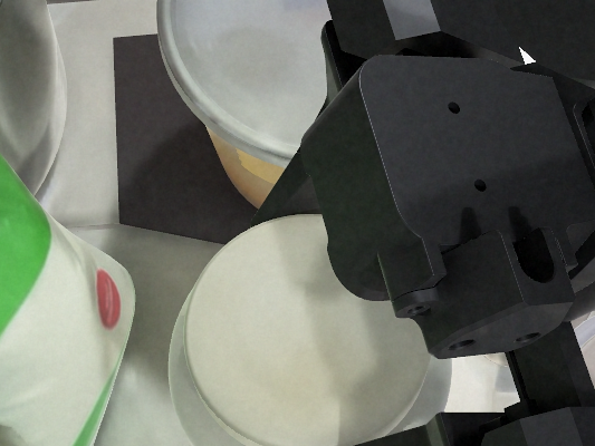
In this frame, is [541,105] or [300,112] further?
[300,112]

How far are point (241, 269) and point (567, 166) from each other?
13.0 cm

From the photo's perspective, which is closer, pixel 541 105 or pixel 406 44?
pixel 541 105

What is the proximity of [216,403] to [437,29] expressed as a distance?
0.13 m

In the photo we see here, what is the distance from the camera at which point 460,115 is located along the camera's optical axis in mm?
271

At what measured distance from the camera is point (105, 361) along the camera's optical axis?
0.50 m

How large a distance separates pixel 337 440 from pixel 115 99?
28.2cm

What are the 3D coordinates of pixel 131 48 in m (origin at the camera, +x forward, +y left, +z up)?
(0.598, 0.083, 0.087)

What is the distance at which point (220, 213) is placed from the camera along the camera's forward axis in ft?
1.84

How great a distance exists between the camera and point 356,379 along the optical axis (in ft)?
1.19

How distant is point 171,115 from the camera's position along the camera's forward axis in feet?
1.91

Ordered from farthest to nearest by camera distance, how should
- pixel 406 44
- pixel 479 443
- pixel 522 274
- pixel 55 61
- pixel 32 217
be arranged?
pixel 55 61 → pixel 32 217 → pixel 406 44 → pixel 479 443 → pixel 522 274

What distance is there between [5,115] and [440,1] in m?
0.22

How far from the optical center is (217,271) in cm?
37.7

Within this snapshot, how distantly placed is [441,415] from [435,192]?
0.07 m

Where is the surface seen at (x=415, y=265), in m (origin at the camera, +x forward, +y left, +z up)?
(0.252, -0.025, -0.009)

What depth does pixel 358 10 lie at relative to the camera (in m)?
0.34

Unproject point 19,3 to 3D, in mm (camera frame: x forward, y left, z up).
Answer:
(469, 109, 86)

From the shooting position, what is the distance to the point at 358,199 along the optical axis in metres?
0.26

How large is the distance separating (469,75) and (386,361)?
0.12m

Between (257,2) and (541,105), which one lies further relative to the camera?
(257,2)

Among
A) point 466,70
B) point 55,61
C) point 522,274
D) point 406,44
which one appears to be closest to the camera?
point 522,274

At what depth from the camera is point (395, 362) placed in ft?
1.20
